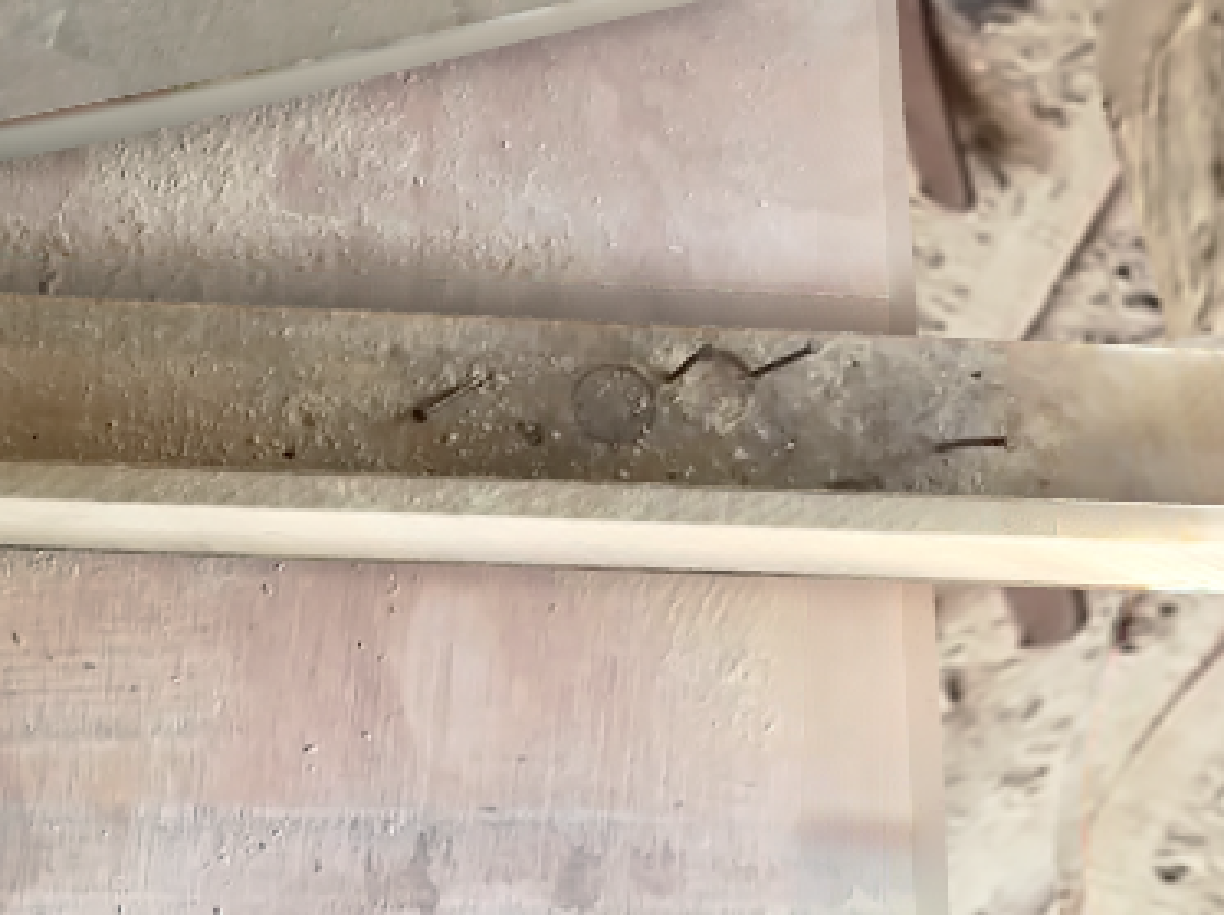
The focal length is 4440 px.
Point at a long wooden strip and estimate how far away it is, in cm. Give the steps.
Location: (283, 454)
Opposite edges: (1044, 586), (1053, 341)
Size in the image = sqrt((1053 - 1044)**2 + (586 - 341)**2) = 245 px
Actual size ~ 7.4 cm
Depth = focal length * actual size / size in the image = 4440 * 7.4 / 245 = 134.1 cm
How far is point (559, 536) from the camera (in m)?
1.255
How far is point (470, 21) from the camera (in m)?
1.312
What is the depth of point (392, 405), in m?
1.271
